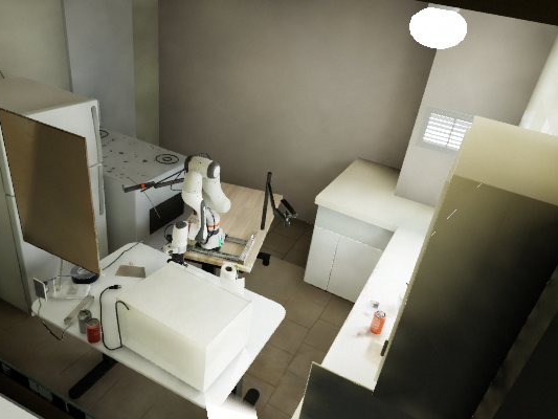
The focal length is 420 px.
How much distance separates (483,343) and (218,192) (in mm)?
1869

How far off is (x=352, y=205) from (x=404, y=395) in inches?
84.15

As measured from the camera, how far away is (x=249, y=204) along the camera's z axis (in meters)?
3.60

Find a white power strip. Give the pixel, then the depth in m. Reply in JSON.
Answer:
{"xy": [90, 300], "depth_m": 2.379}

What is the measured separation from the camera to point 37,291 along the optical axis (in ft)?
7.13

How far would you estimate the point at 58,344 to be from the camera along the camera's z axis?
119.98 inches

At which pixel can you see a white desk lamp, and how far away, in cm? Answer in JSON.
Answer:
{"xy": [64, 289], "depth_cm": 245.1}

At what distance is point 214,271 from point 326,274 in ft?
3.77

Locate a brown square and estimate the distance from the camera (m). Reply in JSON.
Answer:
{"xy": [132, 270], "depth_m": 2.679}

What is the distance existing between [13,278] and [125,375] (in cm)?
108.9

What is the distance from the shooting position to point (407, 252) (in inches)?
114.01

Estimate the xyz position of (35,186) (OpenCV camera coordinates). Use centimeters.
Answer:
(-102.7, -9.5, 182.7)

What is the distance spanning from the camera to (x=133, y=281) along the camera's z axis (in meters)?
2.60

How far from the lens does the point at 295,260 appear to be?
14.018ft

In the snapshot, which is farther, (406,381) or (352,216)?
(352,216)

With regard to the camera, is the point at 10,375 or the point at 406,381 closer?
the point at 406,381

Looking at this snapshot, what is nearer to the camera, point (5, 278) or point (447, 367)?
point (447, 367)

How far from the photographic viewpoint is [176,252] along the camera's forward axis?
2510mm

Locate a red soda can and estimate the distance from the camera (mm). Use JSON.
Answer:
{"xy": [94, 324], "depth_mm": 2124}

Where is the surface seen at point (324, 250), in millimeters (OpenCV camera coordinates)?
(391, 359, 3648)

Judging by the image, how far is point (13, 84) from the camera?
10.140 feet
